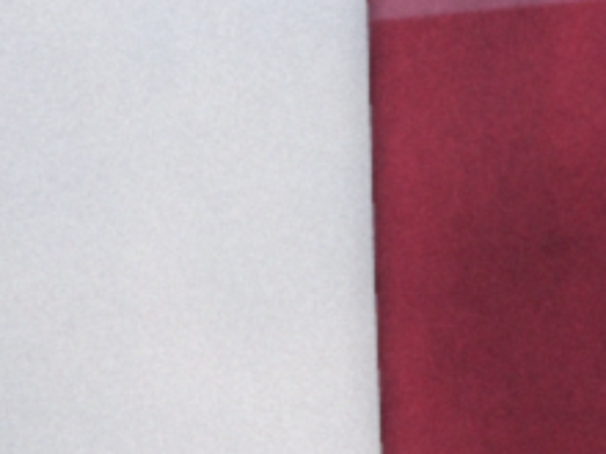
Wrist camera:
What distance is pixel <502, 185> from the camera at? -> Roughly 16.8 cm from the viewpoint.
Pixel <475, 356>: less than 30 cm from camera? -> Yes.
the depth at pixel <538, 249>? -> About 16.4 cm from the camera.
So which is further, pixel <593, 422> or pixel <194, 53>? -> Pixel <194, 53> is more distant.
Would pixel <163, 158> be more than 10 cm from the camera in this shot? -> Yes.
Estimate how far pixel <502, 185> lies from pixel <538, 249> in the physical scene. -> They're about 1.6 cm apart.
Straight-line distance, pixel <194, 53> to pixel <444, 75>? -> roughly 6.3 cm
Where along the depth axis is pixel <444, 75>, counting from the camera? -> 17.7 cm, roughly.
